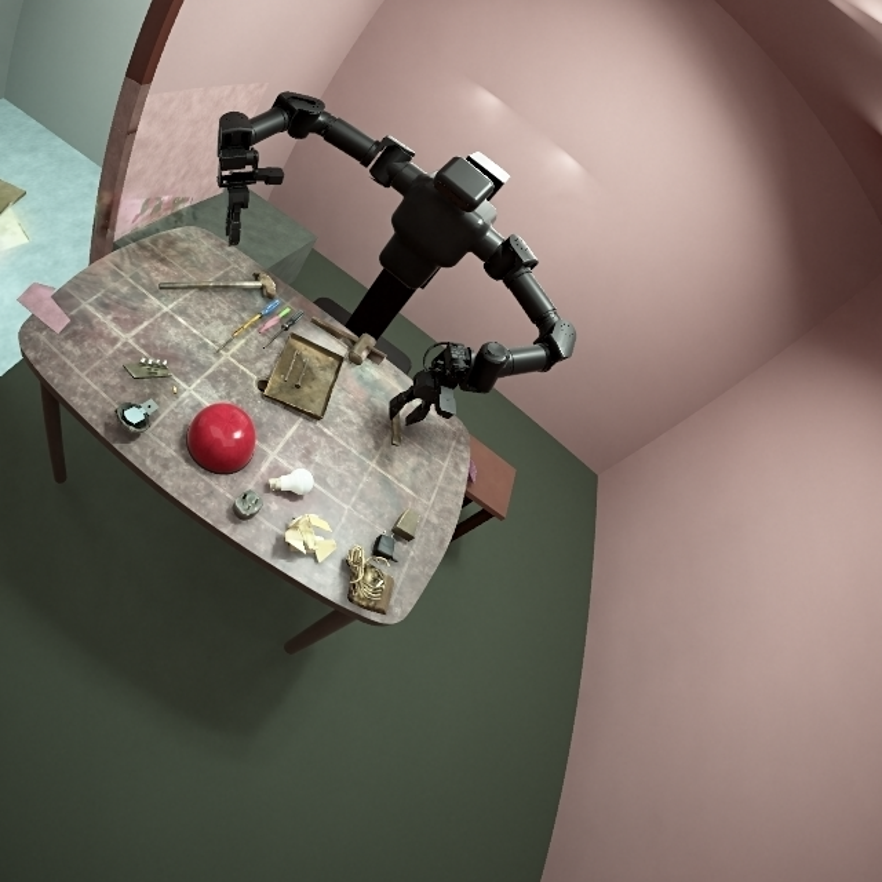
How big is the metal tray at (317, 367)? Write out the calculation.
Physical size: about 16.7 cm
Edge pixels: (276, 363), (333, 388)
Size in the image = sqrt((333 - 276)^2 + (388 - 363)^2) = 62 px
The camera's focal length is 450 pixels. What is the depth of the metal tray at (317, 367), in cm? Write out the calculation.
Distance = focal length * physical size / size in the image = 450 * 16.7 / 62 = 121.2 cm
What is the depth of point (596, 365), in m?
2.767
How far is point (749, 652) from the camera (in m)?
1.457
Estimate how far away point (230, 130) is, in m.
0.818
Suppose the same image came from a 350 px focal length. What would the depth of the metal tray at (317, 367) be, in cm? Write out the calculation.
Distance = focal length * physical size / size in the image = 350 * 16.7 / 62 = 94.3 cm
